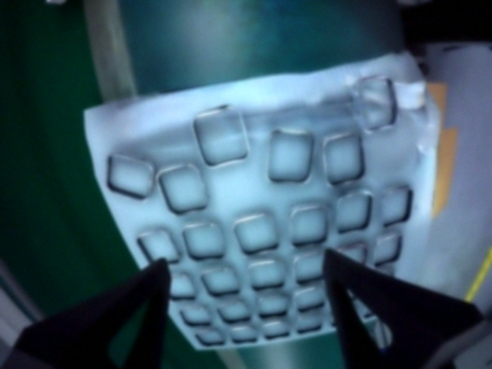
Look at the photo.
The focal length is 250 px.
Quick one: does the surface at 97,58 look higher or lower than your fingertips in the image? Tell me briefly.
The surface at 97,58 is higher in the image.
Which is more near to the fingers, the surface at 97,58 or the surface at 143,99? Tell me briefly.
My pick is the surface at 143,99.
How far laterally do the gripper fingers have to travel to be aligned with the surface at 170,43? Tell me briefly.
Around 0.063 m left.
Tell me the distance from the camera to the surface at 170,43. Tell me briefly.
Looks like 0.185 m.
